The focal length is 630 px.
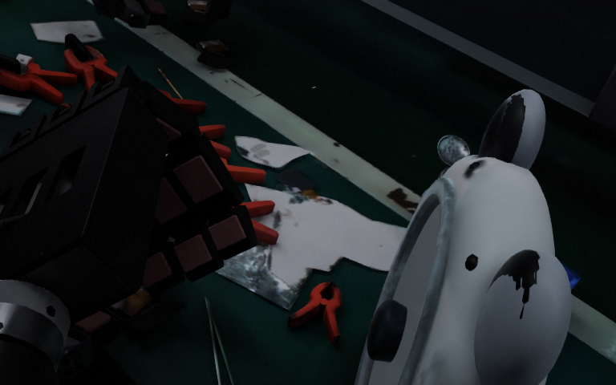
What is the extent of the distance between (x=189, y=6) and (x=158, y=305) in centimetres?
56.6

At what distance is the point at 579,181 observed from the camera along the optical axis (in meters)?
0.74

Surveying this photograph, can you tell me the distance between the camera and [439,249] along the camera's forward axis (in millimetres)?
305

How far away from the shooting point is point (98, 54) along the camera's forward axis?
0.74m

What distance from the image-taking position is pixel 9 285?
25.8 centimetres

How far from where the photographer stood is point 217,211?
446mm

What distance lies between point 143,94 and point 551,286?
0.26 meters

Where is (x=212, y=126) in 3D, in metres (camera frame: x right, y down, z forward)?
(-0.103, -0.072, 0.680)

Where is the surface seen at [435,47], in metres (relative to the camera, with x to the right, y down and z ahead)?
(0.197, -0.223, 0.963)

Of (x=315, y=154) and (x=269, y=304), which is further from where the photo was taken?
(x=315, y=154)

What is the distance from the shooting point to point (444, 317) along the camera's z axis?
0.28 m

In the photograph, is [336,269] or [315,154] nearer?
[336,269]

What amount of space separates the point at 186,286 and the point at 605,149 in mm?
579

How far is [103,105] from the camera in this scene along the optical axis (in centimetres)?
35.4

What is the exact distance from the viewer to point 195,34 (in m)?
0.87

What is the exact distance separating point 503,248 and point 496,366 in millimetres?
60
